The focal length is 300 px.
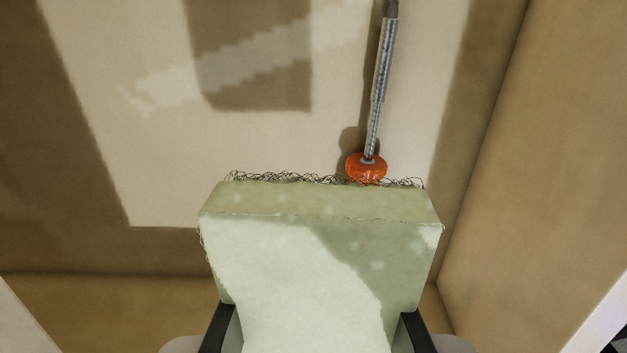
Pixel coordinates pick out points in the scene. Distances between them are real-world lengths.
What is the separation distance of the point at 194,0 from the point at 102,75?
0.278ft

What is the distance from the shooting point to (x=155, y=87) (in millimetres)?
206

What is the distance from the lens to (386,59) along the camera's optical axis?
0.572 feet

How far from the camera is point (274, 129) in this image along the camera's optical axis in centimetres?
22.0

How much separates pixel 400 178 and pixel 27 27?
10.70 inches

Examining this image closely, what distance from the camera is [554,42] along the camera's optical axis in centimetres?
15.5

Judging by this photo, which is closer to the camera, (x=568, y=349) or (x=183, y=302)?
(x=568, y=349)

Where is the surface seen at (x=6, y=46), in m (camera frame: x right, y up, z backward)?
(-0.200, 0.084, -0.195)

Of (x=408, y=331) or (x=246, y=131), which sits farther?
(x=246, y=131)

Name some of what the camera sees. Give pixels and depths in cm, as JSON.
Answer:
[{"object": "pale green block", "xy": [337, 255], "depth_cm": 8.5}]

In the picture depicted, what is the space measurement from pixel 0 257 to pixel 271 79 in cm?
33.7

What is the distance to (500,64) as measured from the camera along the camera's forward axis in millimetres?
192

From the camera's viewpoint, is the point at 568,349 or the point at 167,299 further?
the point at 167,299

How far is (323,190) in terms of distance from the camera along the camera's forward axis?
0.295 feet

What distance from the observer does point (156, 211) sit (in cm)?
26.4

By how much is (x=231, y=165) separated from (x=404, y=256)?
18.1cm

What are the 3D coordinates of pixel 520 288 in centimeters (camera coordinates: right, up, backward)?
(12.2, -6.6, -17.7)

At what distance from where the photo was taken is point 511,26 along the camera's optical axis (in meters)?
0.181
